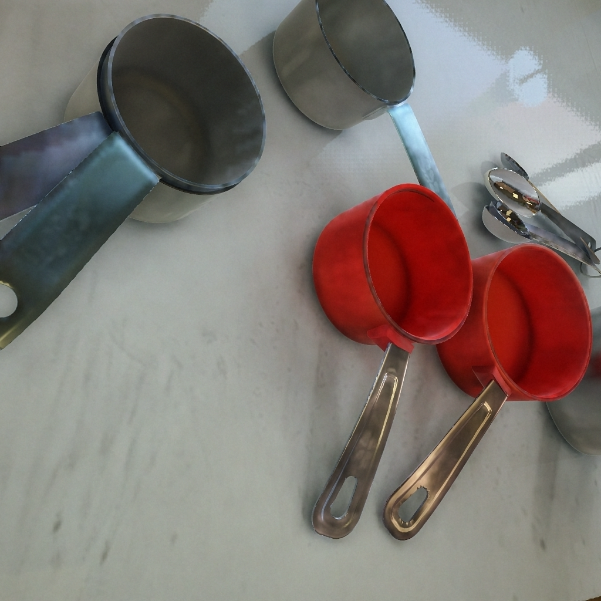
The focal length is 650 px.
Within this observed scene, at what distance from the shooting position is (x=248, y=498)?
0.707 ft

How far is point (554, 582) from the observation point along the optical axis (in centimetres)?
32.0

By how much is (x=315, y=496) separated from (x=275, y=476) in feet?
0.064

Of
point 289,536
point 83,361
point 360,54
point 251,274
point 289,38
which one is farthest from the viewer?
point 360,54

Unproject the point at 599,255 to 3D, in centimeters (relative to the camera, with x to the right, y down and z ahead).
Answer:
(21.8, -3.3, 47.1)

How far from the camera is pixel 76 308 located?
7.62 inches

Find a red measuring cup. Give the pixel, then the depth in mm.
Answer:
(516, 315), 336 mm

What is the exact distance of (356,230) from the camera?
242 mm

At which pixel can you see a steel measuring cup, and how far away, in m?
[342,89], 0.265 m

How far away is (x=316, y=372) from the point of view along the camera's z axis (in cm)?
25.2

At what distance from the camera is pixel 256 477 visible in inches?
8.66

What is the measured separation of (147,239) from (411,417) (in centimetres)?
13.9

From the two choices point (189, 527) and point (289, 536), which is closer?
point (189, 527)

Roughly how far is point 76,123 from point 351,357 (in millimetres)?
143

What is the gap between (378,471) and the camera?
0.260 meters

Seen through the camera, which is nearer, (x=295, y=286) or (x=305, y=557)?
(x=305, y=557)

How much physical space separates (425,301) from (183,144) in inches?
4.86

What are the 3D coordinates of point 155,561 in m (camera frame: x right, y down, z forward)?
(-0.042, 0.076, 0.189)

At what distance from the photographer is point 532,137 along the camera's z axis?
0.449 m
